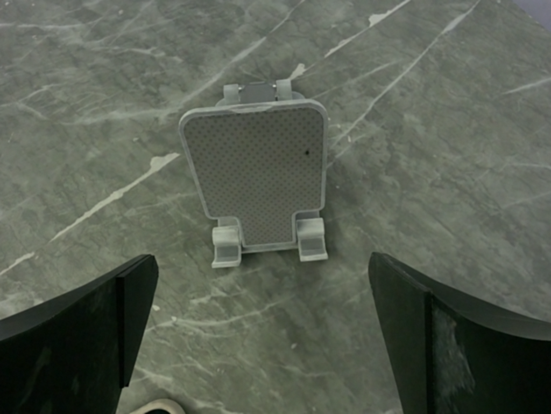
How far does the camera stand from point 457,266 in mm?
222

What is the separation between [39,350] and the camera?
8.1 centimetres

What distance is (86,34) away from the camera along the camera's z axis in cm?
28.5

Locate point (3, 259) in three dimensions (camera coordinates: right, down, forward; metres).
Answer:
(-0.179, 0.034, 0.237)

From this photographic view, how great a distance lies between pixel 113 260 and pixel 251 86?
143 millimetres

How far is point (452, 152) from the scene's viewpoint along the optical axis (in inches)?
9.57

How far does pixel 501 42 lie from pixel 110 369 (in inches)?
12.44

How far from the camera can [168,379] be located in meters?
0.21

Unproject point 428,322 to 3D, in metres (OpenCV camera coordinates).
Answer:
(0.042, 0.031, 0.098)

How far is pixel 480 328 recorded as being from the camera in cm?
7.6

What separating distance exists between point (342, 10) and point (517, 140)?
0.522ft

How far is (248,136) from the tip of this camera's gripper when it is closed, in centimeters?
5.1

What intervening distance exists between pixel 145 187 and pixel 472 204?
0.22 m

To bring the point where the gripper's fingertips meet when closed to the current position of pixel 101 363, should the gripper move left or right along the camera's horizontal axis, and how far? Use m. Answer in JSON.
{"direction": "left", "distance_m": 0.048}

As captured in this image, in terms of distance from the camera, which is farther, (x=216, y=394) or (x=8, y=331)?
(x=216, y=394)

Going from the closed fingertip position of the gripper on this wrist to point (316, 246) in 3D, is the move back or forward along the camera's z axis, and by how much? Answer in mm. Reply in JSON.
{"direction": "forward", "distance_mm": 71}

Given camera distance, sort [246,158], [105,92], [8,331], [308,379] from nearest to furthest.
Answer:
1. [8,331]
2. [246,158]
3. [308,379]
4. [105,92]

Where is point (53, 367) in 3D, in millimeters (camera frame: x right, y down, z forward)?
(-53, 39, 87)

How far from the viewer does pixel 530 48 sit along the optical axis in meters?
0.26

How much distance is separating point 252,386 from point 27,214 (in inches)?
7.38

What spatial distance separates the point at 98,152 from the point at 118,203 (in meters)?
0.04

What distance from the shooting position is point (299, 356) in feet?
0.70

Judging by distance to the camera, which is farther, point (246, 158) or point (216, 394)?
point (216, 394)

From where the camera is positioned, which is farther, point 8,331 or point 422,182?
point 422,182

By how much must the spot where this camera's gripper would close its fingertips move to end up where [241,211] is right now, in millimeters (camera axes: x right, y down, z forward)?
(-14, -15, 50)

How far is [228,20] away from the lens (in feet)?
0.93

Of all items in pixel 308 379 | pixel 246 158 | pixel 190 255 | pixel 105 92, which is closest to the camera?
pixel 246 158
